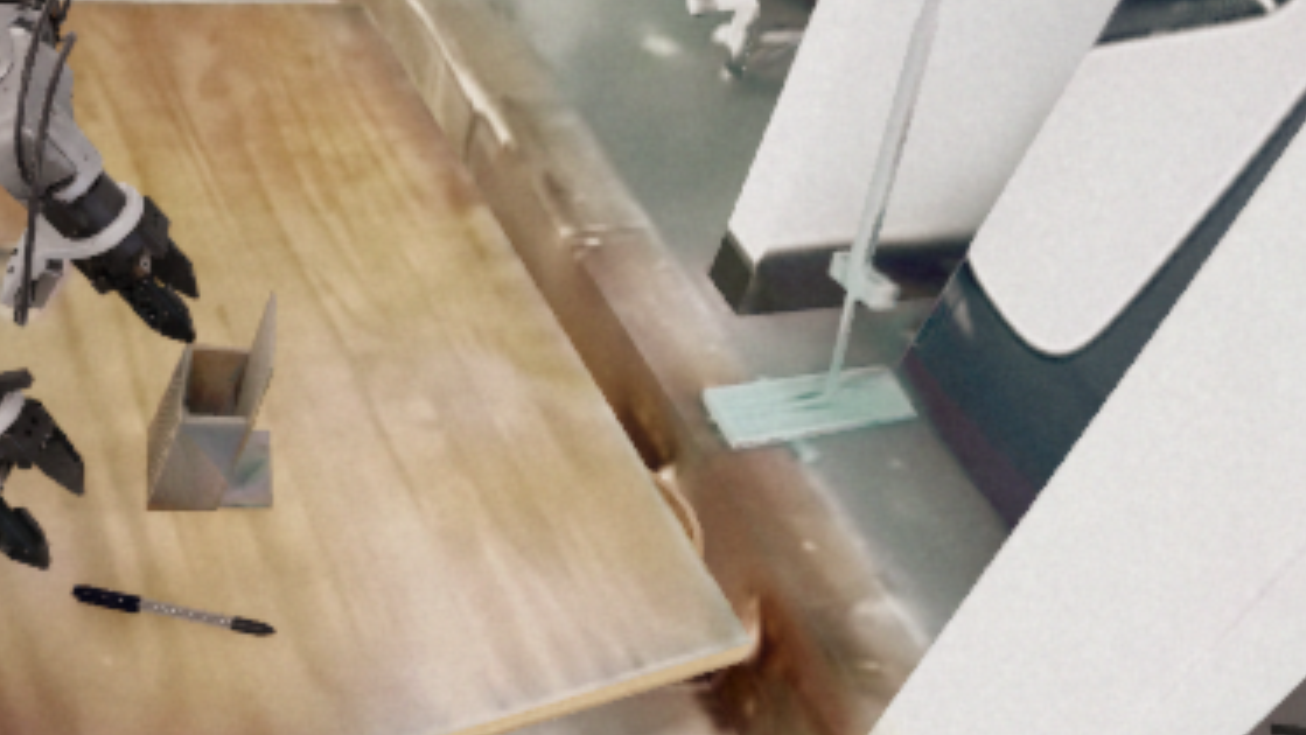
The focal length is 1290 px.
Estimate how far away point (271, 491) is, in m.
1.023
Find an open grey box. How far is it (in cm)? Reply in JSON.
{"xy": [197, 474], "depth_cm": 97.3}
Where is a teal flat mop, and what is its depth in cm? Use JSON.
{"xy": [884, 393], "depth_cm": 206.0}
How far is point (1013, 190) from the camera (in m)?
1.826
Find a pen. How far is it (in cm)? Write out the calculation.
Pixel: (211, 617)
Opposite edges: (70, 591), (276, 632)
Span in pixels = √((276 − 70)² + (632 − 591)²) = 210 px
Physical span ≈ 14.5 cm
Distance from the camera = focal length × physical span ÷ span in pixels = 1290 × 14.5 ÷ 210 = 89.1 cm
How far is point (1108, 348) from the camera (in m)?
1.704
